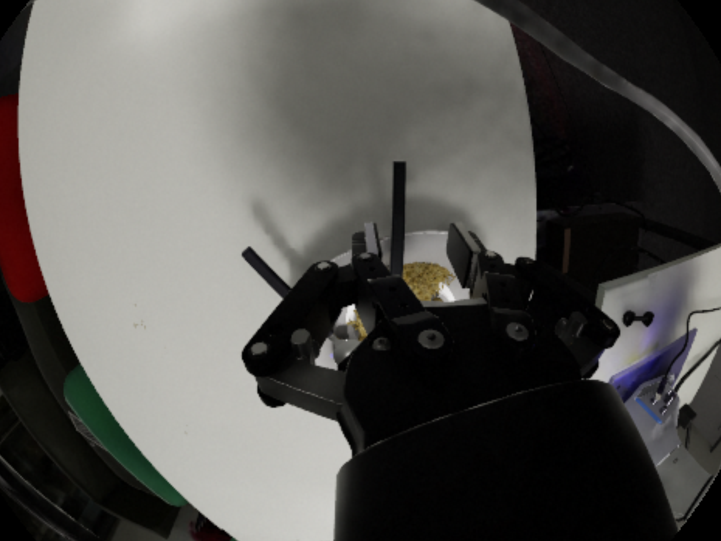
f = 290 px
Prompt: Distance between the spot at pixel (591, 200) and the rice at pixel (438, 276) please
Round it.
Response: 119cm

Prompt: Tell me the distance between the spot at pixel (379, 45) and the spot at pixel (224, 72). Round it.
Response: 15cm

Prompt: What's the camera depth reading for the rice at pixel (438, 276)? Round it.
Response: 27cm

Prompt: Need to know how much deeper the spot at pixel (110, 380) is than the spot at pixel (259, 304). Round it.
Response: 5cm

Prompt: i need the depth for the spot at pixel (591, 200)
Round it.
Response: 95cm

